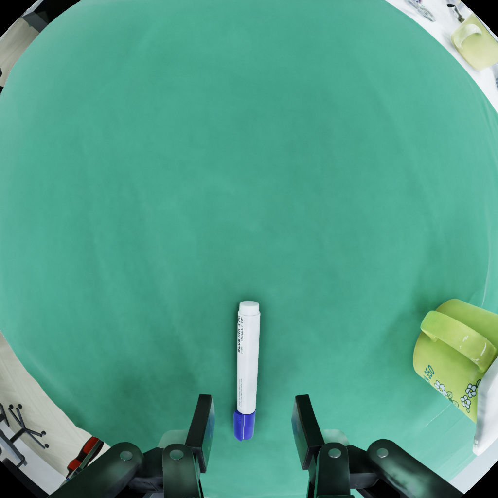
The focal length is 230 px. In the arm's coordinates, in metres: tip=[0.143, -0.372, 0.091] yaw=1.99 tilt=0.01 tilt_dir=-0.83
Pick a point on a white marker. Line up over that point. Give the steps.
White marker: at (244, 372)
Where the gripper would land: (253, 367)
Gap right in the image ≈ -0.006 m
Gap up in the image ≈ -0.004 m
Image right, in the arm's axes = (cos(yaw), sin(yaw)) = (cos(1.99), sin(1.99)) = (-0.407, 0.913)
Image up, in the arm's axes = (-sin(yaw), cos(yaw)) = (-0.913, -0.407)
Move = gap right × image right + gap up × image up = -0.006 × (-0.407, 0.913) + (-0.004) × (-0.913, -0.407) = (0.006, -0.004) m
Goal = tip + move = (0.143, -0.372) + (0.006, -0.004) = (0.149, -0.376) m
Distance to move = √(0.006² + (-0.004)²) = 0.007 m
Lined up before the move (within 0.02 m)? 0.007 < 0.02, so yes
